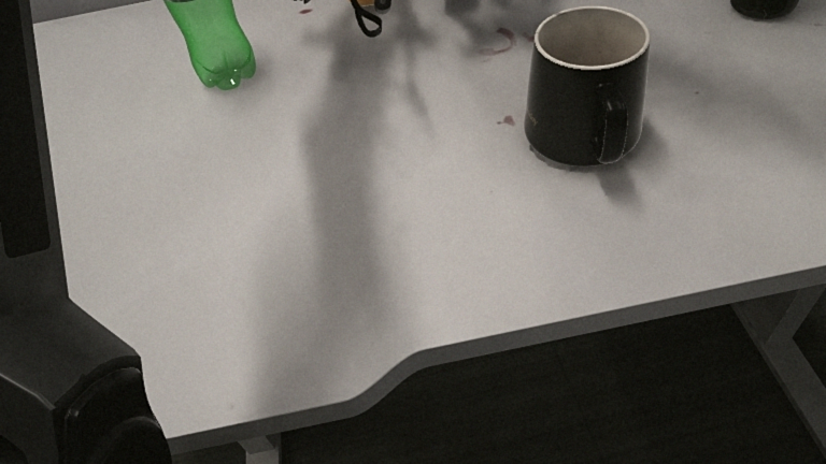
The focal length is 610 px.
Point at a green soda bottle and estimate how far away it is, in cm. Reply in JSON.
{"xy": [214, 25], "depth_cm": 56.9}
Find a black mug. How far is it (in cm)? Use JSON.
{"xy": [611, 47], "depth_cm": 49.5}
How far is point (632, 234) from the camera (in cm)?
44.4
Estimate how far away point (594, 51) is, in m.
0.505
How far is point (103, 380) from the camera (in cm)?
18.4
